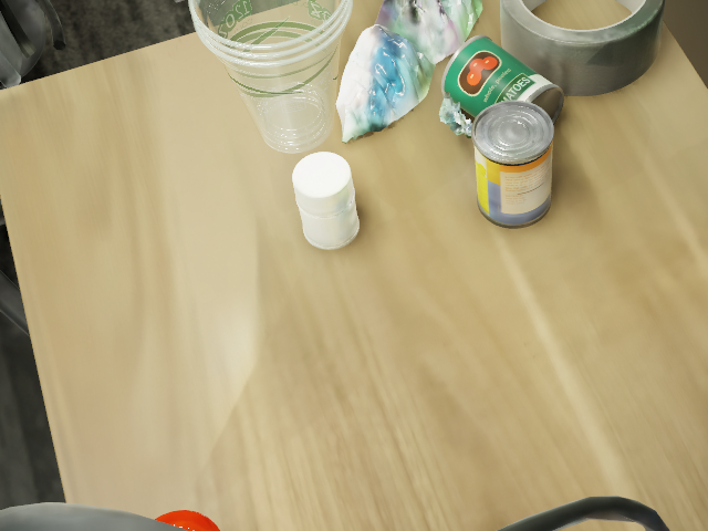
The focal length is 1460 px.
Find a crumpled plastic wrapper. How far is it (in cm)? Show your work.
Pixel: (409, 43)
Edges: (359, 35), (430, 83)
Apparent size = √((430 - 359)² + (83 - 35)²) = 86 px
True size ≈ 5.8 cm
Distance = focal length × true size / apparent size = 1460 × 5.8 / 86 = 98.5 cm
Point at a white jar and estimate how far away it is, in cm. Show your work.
Pixel: (318, 207)
Edges: (316, 152), (336, 248)
Apparent size = √((336 - 316)² + (248 - 152)²) = 98 px
True size ≈ 6.2 cm
Distance = focal length × true size / apparent size = 1460 × 6.2 / 98 = 92.4 cm
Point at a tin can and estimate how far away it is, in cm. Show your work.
Pixel: (521, 172)
Edges: (512, 100), (512, 228)
Apparent size = 228 - 100 = 128 px
True size ≈ 7.8 cm
Distance = focal length × true size / apparent size = 1460 × 7.8 / 128 = 89.0 cm
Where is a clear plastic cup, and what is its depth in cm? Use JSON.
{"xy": [293, 86], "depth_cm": 86.4}
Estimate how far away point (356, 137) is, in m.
0.938
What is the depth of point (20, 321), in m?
2.045
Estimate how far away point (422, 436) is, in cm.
80.9
